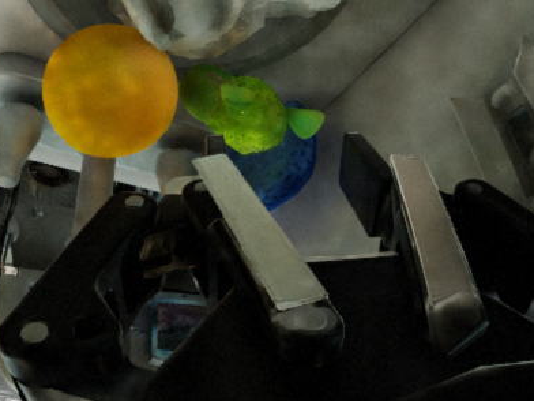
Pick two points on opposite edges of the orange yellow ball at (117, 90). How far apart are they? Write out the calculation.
Real span ≈ 6.1 cm
Edge pixels: (42, 90), (178, 90)
Span in pixels = 178 − 42 = 136 px
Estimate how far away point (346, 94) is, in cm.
26.2
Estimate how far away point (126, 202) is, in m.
0.115
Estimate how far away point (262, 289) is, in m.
0.077
